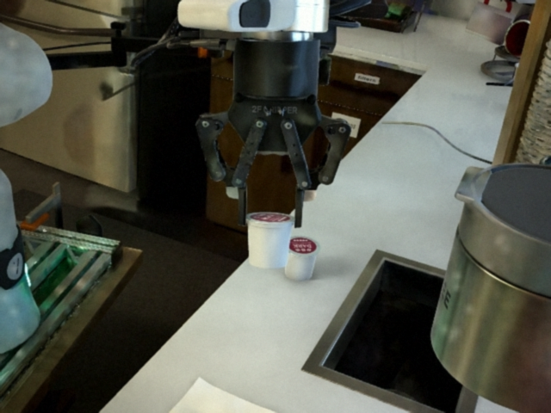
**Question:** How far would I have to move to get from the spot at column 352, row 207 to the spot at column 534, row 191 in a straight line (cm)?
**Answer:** 64.4 cm

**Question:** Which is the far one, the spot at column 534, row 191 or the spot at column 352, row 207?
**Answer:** the spot at column 352, row 207

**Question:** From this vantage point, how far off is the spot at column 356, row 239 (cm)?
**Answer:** 97.9 cm

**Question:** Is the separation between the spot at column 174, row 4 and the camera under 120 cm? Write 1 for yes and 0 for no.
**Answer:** 0

